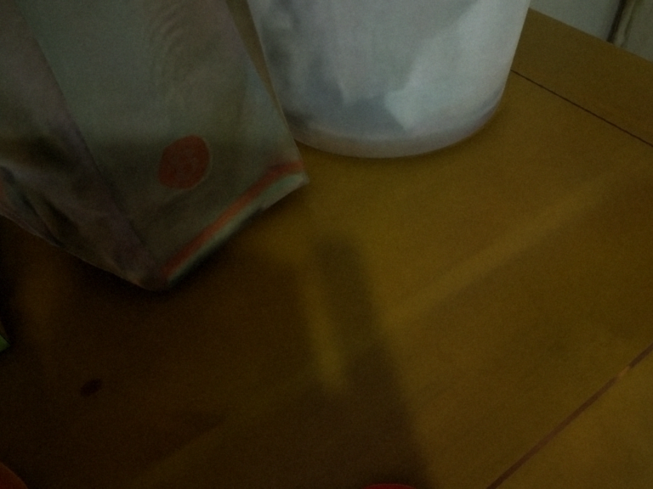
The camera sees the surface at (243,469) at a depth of 20.1 cm.
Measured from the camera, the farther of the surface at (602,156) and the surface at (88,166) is the surface at (602,156).
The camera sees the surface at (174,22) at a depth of 19.3 cm.
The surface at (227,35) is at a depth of 21.7 cm.
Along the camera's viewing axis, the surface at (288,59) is 27.7 cm out.
